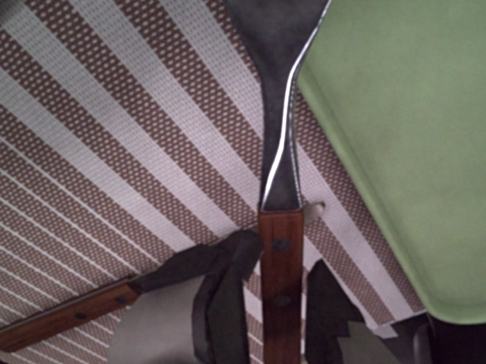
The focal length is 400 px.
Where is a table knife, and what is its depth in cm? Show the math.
Location: (12, 342)
Opposite edges: (72, 297), (83, 324)
Apparent span = √((83 - 72)² + (324 - 297)²) = 29 px
Actual span ≈ 1.5 cm
Distance = focal length × actual span / apparent span = 400 × 1.5 / 29 = 20.7 cm
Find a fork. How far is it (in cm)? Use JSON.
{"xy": [279, 28], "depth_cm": 7.9}
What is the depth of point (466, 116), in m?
0.147
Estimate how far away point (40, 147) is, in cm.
15.2
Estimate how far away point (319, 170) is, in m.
0.166
